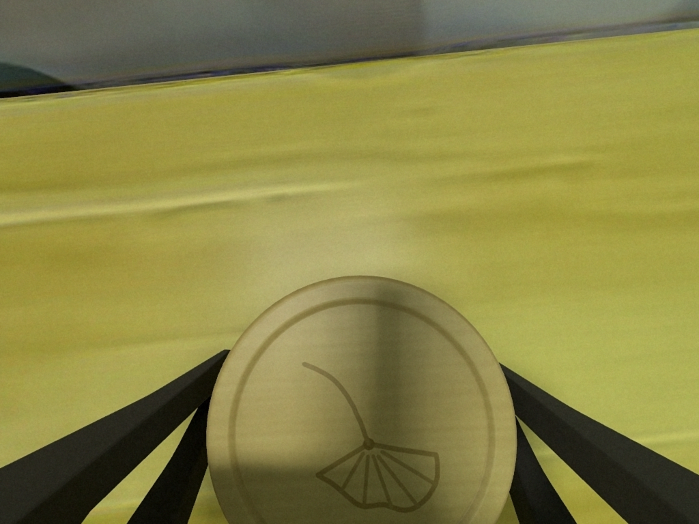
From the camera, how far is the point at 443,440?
0.07 meters

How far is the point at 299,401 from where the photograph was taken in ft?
0.23

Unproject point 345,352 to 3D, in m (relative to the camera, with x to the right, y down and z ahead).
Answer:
(-0.001, 0.023, 0.071)

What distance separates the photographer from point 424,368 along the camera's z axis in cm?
7.1

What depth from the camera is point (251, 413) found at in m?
0.07

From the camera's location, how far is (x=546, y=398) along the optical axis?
77 mm

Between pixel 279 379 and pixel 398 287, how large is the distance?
3.8 cm

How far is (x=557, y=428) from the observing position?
6.9cm

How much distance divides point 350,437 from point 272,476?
0.02m

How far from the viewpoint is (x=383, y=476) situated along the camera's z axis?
6.8 centimetres

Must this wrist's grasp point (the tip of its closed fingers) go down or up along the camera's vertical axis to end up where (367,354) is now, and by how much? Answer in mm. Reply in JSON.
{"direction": "up", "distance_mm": 17}

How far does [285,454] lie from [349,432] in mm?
16

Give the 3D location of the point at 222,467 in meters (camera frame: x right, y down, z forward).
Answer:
(-0.031, 0.050, 0.068)

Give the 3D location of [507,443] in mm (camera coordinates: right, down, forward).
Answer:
(38, 44, 68)

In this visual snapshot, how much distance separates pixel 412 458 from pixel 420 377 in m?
0.02

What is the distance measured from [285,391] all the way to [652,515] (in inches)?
2.86

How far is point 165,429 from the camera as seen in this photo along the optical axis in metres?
0.07

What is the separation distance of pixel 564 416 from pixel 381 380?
4.6 centimetres

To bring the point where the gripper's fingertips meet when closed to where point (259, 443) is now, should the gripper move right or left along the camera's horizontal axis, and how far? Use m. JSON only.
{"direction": "left", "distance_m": 0.025}

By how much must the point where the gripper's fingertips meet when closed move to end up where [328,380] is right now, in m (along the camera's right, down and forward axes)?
(-0.008, -0.011, -0.039)

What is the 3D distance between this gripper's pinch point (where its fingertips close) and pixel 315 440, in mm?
42

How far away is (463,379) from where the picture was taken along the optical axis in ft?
0.23
